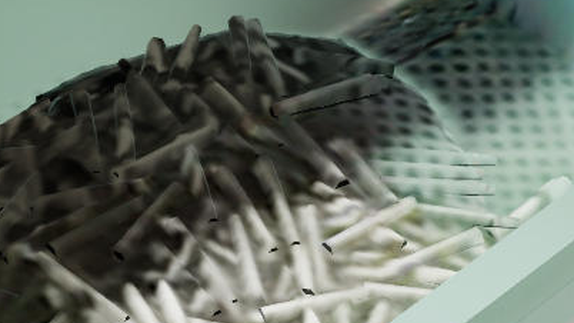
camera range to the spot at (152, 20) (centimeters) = 58.1
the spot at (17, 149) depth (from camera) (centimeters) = 53.8
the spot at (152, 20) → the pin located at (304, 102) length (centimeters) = 4.7
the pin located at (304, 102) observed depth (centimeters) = 55.2
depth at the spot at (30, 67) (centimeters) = 56.8
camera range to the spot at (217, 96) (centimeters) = 55.2
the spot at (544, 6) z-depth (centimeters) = 58.5
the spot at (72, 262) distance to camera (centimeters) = 51.7
